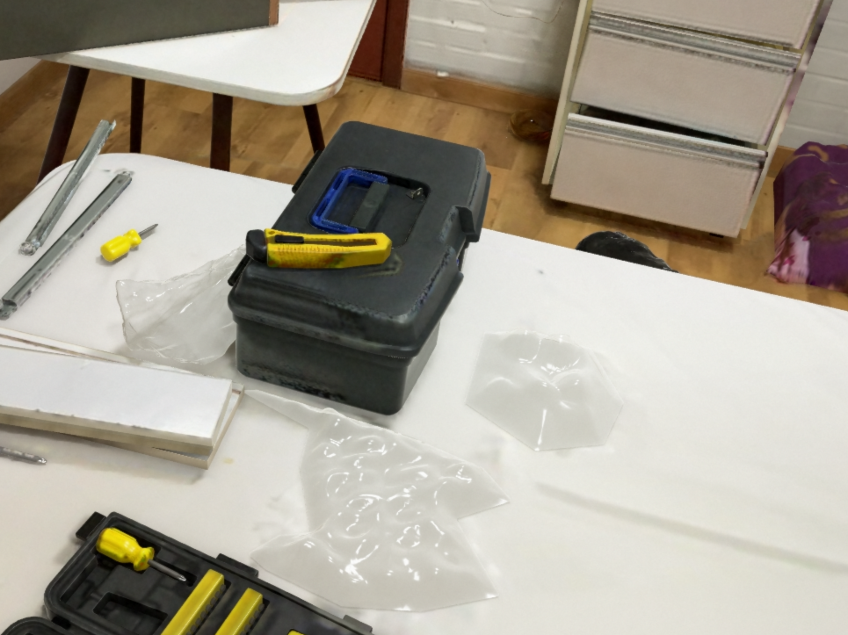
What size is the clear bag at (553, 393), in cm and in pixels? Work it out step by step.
Actual span ≈ 16.4 cm
Endpoints: (477, 357), (614, 422)
Span in pixels = √((614 - 477)² + (422 - 357)²) = 152 px
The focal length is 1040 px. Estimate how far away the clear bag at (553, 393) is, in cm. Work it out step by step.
Distance from the camera = focal length · actual span / span in pixels = 1040 · 16.4 / 152 = 112.2 cm
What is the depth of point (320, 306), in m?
1.02
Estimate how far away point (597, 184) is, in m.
2.41
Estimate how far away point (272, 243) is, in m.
1.04
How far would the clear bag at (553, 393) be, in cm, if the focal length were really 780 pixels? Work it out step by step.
Distance from the camera = focal length · actual span / span in pixels = 780 · 16.4 / 152 = 84.2 cm
